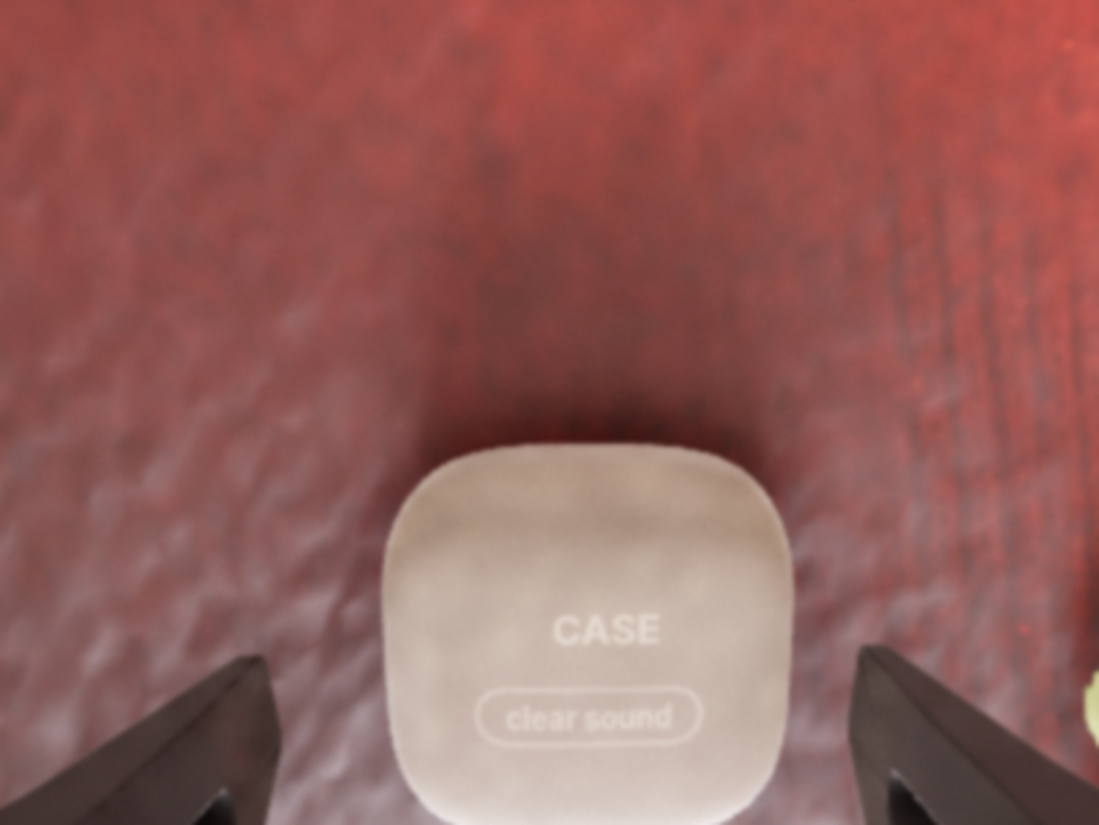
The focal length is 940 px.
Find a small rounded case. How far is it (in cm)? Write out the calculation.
Pixel: (599, 655)
Endpoints: (385, 641), (790, 641)
Apparent span = 790 - 385 = 405 px
Real span ≈ 4.8 cm
Depth = focal length · real span / apparent span = 940 · 4.8 / 405 = 11.1 cm
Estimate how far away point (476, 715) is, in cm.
10.8
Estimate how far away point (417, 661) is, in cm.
10.8
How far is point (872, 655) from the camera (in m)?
0.105
